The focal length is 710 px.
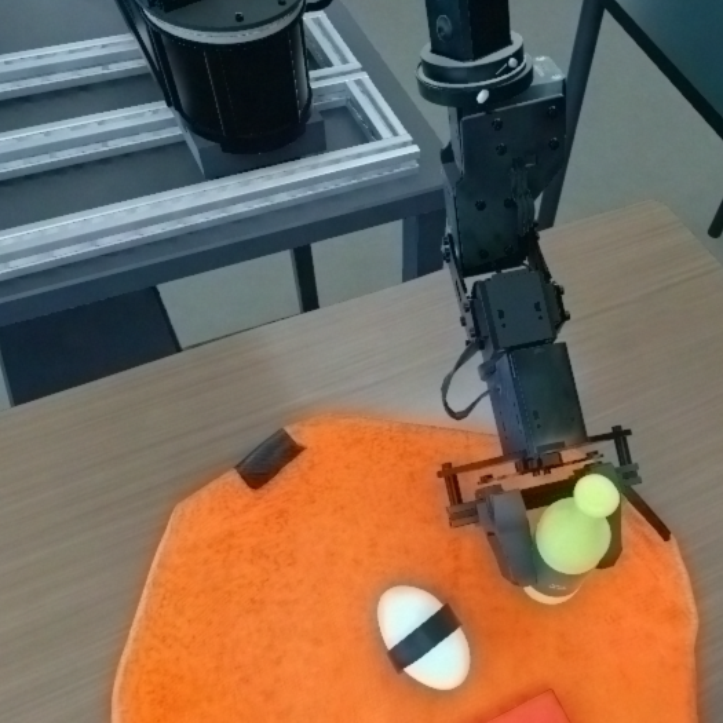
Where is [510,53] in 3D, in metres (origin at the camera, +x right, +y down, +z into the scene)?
(0.061, -0.117, 0.296)

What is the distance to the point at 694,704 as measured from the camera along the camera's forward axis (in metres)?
0.32

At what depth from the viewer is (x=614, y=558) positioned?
31.9 cm

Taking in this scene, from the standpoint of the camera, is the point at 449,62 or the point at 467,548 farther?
the point at 467,548

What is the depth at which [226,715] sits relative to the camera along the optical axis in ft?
1.09

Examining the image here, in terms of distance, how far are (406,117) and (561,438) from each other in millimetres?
377

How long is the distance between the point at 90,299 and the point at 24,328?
1.154 feet

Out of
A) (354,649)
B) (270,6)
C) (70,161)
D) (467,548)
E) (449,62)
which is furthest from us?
(70,161)

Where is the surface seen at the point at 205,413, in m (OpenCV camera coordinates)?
(-0.091, 0.035, 0.450)

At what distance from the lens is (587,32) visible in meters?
1.05

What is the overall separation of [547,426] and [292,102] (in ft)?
0.97

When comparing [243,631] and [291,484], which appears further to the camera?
[291,484]

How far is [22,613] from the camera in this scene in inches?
14.76

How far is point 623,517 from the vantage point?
15.19 inches

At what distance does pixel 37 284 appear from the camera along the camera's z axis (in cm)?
50.0

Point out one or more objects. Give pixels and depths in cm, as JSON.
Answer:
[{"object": "white egg", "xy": [411, 627], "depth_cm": 32.0}]

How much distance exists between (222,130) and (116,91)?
166 mm

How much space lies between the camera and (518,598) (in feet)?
1.18
